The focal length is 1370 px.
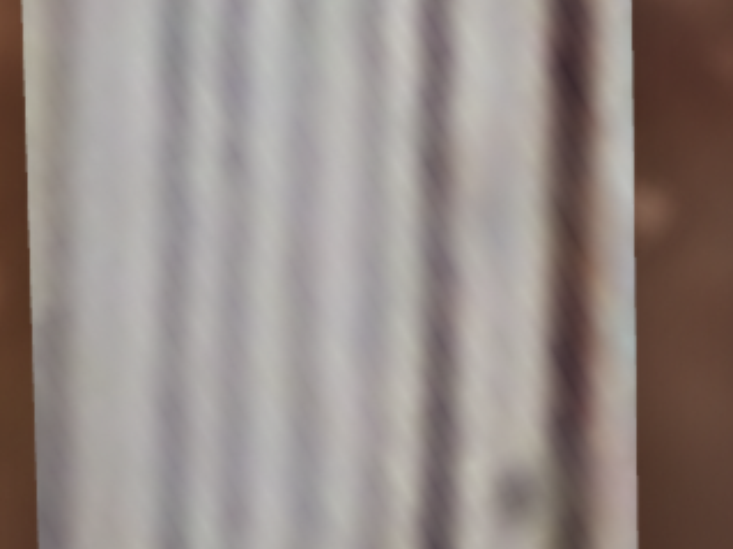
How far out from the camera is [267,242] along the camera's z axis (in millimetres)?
75

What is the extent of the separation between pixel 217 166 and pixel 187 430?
0.014m

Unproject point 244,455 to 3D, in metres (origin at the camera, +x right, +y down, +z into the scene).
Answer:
(-0.007, 0.010, 0.075)

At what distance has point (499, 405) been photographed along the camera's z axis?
0.245 feet

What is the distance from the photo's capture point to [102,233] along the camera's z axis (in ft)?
0.249

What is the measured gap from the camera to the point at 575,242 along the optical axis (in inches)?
2.94

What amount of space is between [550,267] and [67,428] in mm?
28

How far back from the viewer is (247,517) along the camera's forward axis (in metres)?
0.075

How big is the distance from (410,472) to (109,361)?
0.017 meters

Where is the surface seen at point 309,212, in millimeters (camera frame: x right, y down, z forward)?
(-3, -3, 75)

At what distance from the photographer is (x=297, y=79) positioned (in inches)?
2.98

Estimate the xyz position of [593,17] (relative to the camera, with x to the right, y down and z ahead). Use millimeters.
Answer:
(13, -14, 75)

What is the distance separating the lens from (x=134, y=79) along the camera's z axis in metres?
0.076

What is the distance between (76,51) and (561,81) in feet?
0.088

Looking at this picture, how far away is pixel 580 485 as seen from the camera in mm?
74

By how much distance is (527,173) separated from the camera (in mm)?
75
